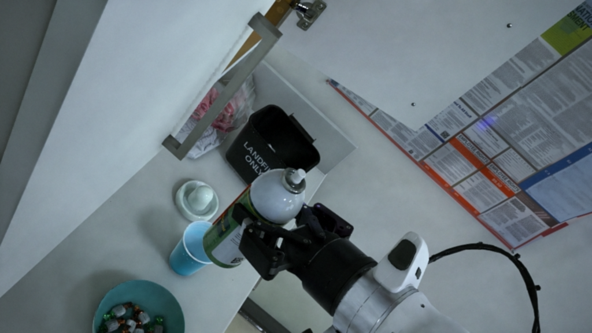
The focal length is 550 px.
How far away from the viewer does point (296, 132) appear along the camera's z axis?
1.38m

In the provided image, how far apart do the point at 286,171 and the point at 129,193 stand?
68.8 centimetres

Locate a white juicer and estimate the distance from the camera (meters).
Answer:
[195,202], 1.261 meters

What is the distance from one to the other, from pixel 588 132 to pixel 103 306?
106.9 cm

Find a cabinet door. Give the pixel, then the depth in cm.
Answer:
(98, 106), 30.8 cm

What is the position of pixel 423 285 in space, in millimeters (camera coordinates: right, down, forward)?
(391, 366, 1701)

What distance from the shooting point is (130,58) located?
28.8cm

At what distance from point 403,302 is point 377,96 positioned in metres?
0.56

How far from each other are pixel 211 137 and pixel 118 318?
1.612 feet

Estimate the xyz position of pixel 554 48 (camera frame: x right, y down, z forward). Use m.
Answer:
(0.531, -0.243, 1.137)

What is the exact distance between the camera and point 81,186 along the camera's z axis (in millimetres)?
450

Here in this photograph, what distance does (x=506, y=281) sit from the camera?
1554 millimetres

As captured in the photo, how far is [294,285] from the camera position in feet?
6.47

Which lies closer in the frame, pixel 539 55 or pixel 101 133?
pixel 101 133

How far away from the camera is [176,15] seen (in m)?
0.30

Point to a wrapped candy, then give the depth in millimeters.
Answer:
[108,325], 1034 millimeters

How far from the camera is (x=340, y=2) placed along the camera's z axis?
900 millimetres

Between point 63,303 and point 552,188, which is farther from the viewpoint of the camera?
point 552,188

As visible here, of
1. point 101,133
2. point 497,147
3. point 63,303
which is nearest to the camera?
point 101,133

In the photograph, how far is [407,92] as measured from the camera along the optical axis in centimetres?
101.8
